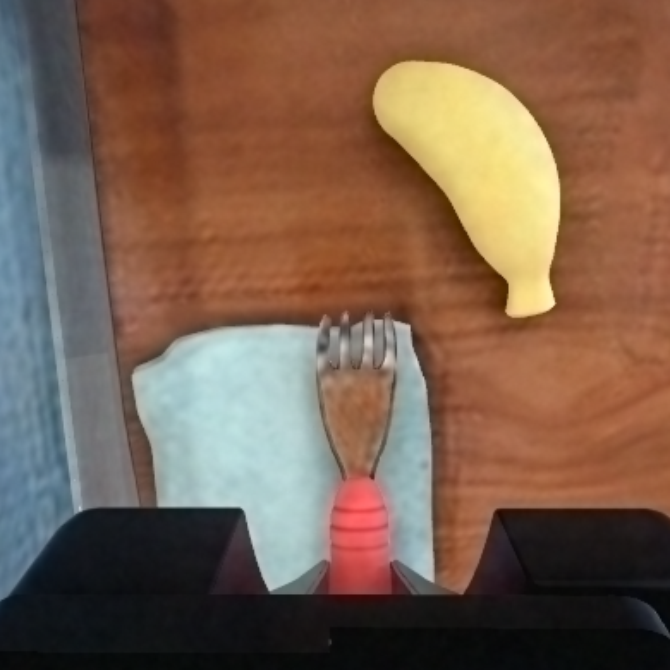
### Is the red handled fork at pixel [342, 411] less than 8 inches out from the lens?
Yes

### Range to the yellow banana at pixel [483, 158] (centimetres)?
14.2

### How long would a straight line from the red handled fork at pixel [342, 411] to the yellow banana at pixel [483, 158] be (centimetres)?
9.0

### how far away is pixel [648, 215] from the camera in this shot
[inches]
6.6

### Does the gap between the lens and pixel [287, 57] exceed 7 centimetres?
Yes

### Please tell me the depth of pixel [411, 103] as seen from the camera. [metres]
0.145

